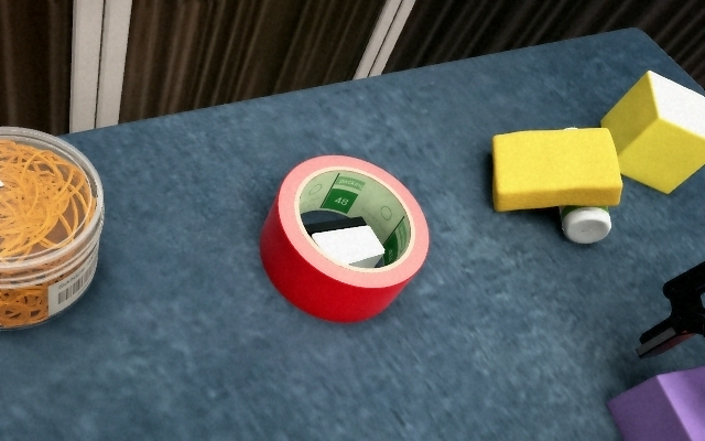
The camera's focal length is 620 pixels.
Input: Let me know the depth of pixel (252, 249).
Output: It's about 400 mm away.
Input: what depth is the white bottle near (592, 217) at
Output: Somewhere near 492 mm.
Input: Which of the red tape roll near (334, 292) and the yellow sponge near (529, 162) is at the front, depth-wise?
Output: Should be the red tape roll.
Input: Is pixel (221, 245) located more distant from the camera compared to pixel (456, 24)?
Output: no
